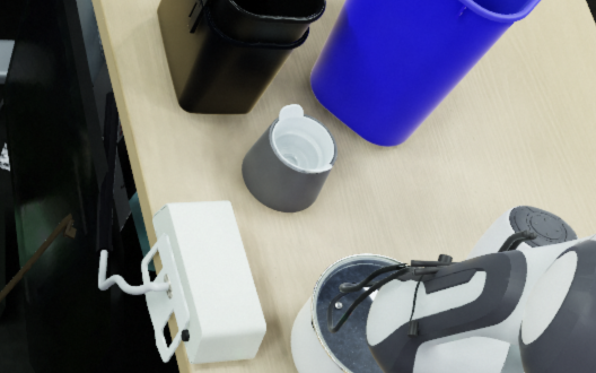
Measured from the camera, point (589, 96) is 2.18 m away.
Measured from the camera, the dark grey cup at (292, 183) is 1.84 m away.
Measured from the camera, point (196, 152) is 1.88 m away.
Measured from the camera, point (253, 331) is 1.71 m away.
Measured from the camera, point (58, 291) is 2.32 m away.
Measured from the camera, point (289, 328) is 1.80 m away.
